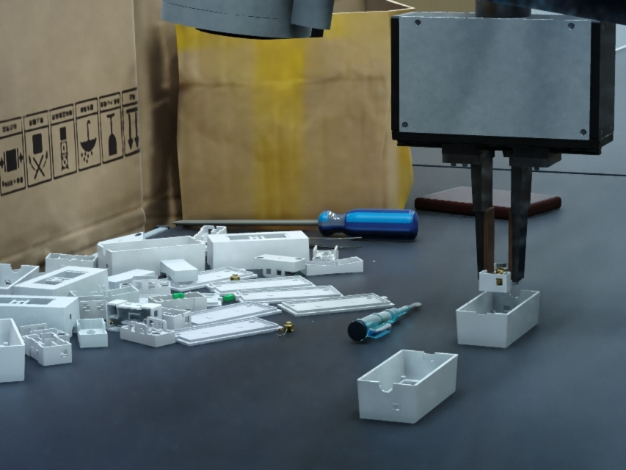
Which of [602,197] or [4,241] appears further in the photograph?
[602,197]

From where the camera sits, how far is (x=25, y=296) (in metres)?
1.365

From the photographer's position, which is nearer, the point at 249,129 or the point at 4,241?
the point at 4,241

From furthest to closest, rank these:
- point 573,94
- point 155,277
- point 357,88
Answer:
point 357,88 > point 155,277 > point 573,94

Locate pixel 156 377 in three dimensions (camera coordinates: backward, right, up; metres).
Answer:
(-1.235, -0.097, -0.089)

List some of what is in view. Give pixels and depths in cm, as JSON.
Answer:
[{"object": "blue handled screwdriver", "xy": [365, 229], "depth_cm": 167.1}, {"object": "white rocker", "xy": [183, 269], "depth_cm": 149.8}, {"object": "dark red rectangular slab", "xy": [441, 200], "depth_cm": 180.5}]

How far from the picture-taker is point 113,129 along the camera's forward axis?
1663mm

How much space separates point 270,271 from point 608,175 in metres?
0.577

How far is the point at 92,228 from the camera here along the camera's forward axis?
1.635m

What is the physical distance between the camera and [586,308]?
1.417 m

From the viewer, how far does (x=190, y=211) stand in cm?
173.7

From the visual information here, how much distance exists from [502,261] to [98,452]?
1.909 ft

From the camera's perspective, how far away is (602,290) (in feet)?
4.840

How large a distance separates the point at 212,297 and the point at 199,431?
1.120 feet

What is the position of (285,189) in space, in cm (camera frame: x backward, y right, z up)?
(-171.5, -2.4, 4.0)

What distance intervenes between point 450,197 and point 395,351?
53.6cm

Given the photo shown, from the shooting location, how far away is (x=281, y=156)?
5.599 ft

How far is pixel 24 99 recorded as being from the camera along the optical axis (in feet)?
4.989
